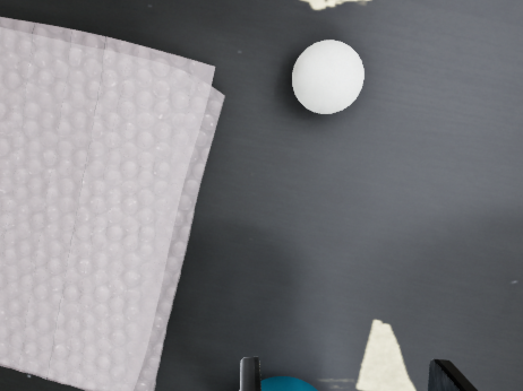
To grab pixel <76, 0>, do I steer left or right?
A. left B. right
A.

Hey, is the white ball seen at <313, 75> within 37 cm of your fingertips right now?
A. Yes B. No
A.

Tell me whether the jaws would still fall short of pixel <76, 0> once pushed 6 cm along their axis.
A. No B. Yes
B.

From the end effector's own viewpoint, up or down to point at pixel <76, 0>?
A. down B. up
B.

